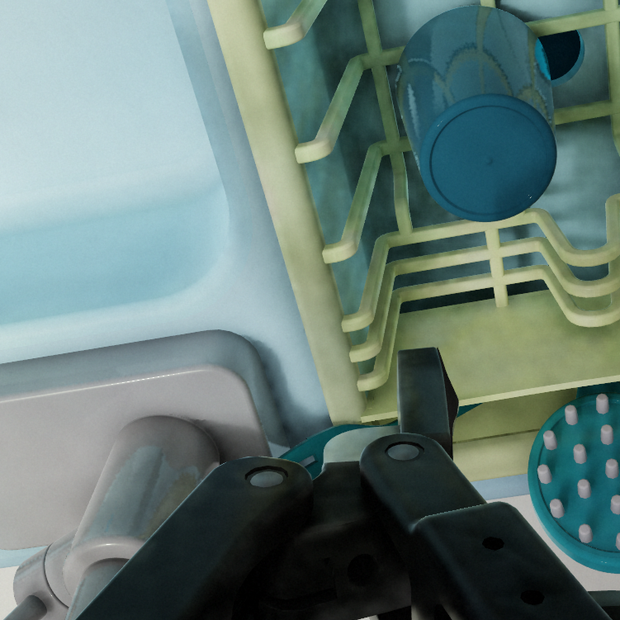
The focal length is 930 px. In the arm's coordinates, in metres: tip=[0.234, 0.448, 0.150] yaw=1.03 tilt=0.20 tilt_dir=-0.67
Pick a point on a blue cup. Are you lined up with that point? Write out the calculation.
Blue cup: at (497, 160)
Where the gripper would land: (501, 164)
Error right in the picture: about -0.008 m
Error up in the picture: about 0.025 m
Picture right, in the arm's axes = (cos(yaw), sin(yaw)) = (cos(1.03), sin(1.03)) = (0.515, 0.857)
Picture up, in the arm's axes = (-sin(yaw), cos(yaw)) = (-0.857, 0.515)
Move = error right * picture right + error up * picture up = -0.008 * (0.515, 0.857) + 0.025 * (-0.857, 0.515) = (-0.026, 0.006) m
New position = tip + move = (0.234, 0.448) + (-0.026, 0.006) = (0.208, 0.454) m
Length of the move = sqrt((-0.026)^2 + 0.006^2) = 0.027 m
Lined up (within 0.02 m)? 0.027 >= 0.02, so no
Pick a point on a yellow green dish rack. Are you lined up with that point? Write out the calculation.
Yellow green dish rack: at (504, 339)
Where the gripper would land: (501, 164)
Error right in the picture: about -0.002 m
Error up in the picture: about -0.033 m
Picture right, in the arm's axes = (cos(yaw), sin(yaw)) = (cos(1.03), sin(1.03)) = (0.515, 0.857)
Picture up, in the arm's axes = (-sin(yaw), cos(yaw)) = (-0.857, 0.515)
Move = error right * picture right + error up * picture up = -0.002 * (0.515, 0.857) + (-0.033) * (-0.857, 0.515) = (0.027, -0.019) m
New position = tip + move = (0.234, 0.448) + (0.027, -0.019) = (0.261, 0.429) m
Length of the move = sqrt(0.027^2 + (-0.019)^2) = 0.033 m
Lined up (within 0.02 m)? 0.033 >= 0.02, so no
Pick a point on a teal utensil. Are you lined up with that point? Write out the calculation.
Teal utensil: at (584, 495)
Where the gripper would land: (501, 164)
Error right in the picture: about 0.014 m
Error up in the picture: about -0.048 m
Picture right, in the arm's axes = (cos(yaw), sin(yaw)) = (cos(1.03), sin(1.03)) = (0.515, 0.857)
Picture up, in the arm's axes = (-sin(yaw), cos(yaw)) = (-0.857, 0.515)
Move = error right * picture right + error up * picture up = 0.014 * (0.515, 0.857) + (-0.048) * (-0.857, 0.515) = (0.048, -0.013) m
New position = tip + move = (0.234, 0.448) + (0.048, -0.013) = (0.282, 0.435) m
Length of the move = sqrt(0.048^2 + (-0.013)^2) = 0.050 m
Lined up (within 0.02 m)? 0.050 >= 0.02, so no
